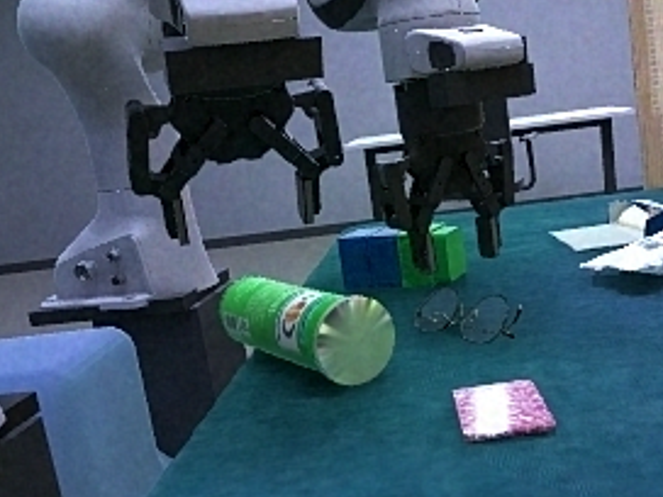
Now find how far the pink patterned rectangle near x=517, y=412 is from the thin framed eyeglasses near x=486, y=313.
My estimate is 20.6 centimetres.
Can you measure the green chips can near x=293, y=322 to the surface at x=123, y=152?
Estimated: 47.3 centimetres.
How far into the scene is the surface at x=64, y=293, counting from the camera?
Around 114.4 centimetres.
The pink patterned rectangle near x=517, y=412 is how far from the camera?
55.2 centimetres, roughly.
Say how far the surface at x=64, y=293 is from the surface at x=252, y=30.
That's roughly 73.6 centimetres.
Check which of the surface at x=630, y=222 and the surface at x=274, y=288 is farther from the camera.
The surface at x=630, y=222 is farther.
